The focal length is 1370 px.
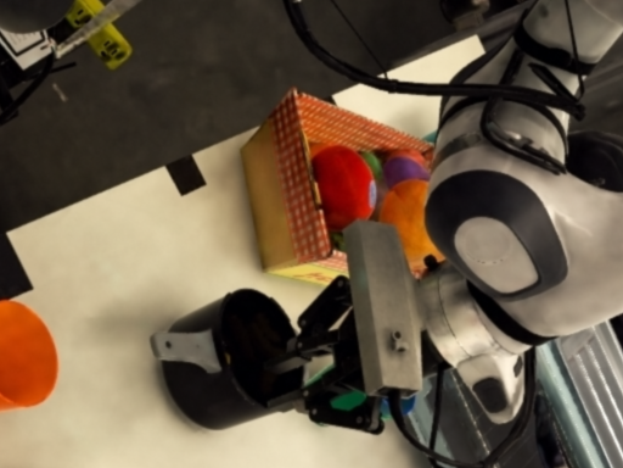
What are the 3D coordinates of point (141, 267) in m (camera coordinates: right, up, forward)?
(-0.154, -0.030, 1.242)

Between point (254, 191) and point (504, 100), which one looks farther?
point (254, 191)

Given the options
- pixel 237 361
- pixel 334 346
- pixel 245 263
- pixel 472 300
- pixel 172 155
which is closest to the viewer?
pixel 472 300

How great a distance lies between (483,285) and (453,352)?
0.287 ft

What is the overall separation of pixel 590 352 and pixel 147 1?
1.586m

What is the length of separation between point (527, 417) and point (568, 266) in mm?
140

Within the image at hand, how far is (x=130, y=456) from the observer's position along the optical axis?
1141 mm

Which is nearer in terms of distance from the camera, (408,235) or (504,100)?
(504,100)

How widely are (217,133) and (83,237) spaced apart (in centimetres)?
164.2

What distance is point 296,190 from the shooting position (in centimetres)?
136.0

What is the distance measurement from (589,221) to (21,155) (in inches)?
60.64

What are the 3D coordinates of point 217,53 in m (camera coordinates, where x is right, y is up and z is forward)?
(-0.202, 0.386, 2.934)

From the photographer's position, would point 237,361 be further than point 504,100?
Yes

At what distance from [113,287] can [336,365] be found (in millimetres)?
219

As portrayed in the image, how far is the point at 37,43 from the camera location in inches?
45.86

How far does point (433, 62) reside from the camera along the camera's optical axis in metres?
1.915

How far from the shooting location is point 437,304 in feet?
3.378

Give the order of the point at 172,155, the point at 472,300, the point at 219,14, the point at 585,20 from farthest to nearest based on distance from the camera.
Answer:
the point at 219,14 > the point at 172,155 > the point at 472,300 > the point at 585,20

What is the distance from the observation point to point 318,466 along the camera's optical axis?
4.420 ft

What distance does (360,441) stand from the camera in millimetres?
1423

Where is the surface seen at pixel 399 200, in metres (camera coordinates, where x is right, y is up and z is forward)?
(0.090, 0.034, 1.398)

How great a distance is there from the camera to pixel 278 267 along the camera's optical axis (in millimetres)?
1374

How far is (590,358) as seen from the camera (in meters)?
1.464
